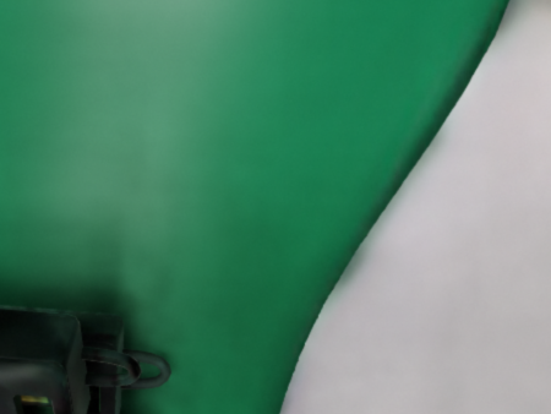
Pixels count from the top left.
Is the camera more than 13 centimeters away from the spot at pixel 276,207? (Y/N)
Y
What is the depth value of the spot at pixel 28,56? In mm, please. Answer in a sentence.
The estimated depth of the spot at pixel 28,56 from the camera is 197 millimeters.
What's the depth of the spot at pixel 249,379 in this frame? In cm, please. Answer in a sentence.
The camera is separated from the spot at pixel 249,379 by 23.9 centimeters.
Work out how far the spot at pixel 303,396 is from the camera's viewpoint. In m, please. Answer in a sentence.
In this image, the depth of the spot at pixel 303,396 is roughly 0.233 meters.
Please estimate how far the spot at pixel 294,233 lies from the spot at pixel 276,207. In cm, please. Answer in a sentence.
The 3D distance between the spot at pixel 294,233 and the spot at pixel 276,207 comes to 0.9 centimeters.
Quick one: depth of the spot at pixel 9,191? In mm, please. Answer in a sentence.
The camera is separated from the spot at pixel 9,191 by 212 millimeters.
